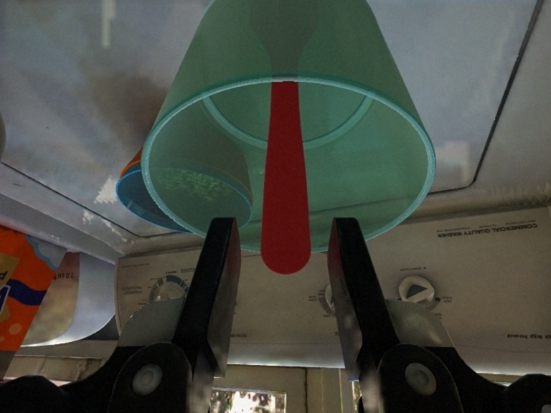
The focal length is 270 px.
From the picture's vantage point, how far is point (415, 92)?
0.680ft

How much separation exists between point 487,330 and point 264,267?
0.946 feet

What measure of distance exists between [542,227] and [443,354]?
0.361 m

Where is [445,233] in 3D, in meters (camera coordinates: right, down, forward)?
(0.211, 0.034, 0.330)

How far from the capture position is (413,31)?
0.171 meters

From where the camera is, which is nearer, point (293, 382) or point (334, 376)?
point (334, 376)

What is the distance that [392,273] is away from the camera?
0.346 metres

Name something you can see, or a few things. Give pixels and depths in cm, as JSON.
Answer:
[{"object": "small washer knob", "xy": [415, 293], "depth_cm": 32.1}, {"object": "red spoon", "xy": [292, 252], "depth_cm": 11.2}]

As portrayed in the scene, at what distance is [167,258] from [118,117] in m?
0.297

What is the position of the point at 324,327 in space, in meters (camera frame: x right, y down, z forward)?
(0.070, 0.170, 0.379)

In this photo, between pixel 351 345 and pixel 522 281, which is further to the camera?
pixel 522 281

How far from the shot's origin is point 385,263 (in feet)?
1.148

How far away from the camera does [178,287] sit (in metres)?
0.460

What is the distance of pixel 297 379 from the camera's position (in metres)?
0.609

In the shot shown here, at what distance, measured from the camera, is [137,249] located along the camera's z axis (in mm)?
511

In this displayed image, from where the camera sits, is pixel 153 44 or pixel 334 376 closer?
pixel 153 44

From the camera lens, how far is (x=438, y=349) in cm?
5.2

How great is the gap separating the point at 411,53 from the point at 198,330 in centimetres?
21.1
